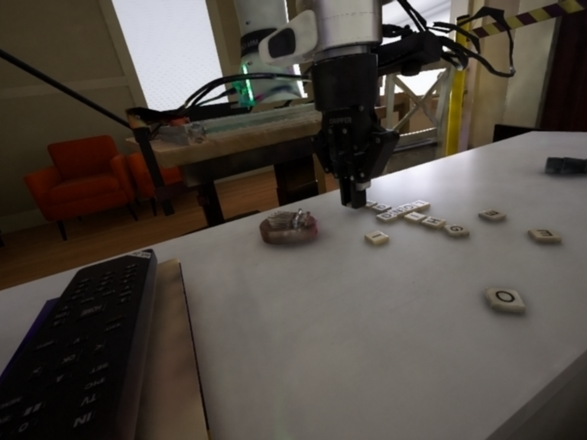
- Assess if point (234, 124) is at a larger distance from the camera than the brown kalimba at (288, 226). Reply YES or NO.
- YES
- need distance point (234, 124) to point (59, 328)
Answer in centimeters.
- Roughly 48.4 cm
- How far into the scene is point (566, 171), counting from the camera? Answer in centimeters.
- Roughly 37.4 cm
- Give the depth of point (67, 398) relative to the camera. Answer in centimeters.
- Roughly 11.0 cm
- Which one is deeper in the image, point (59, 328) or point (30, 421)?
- Point (59, 328)
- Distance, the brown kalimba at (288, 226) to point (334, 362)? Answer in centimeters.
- Roughly 17.2 cm
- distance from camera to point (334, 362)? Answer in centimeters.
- Roughly 16.5 cm
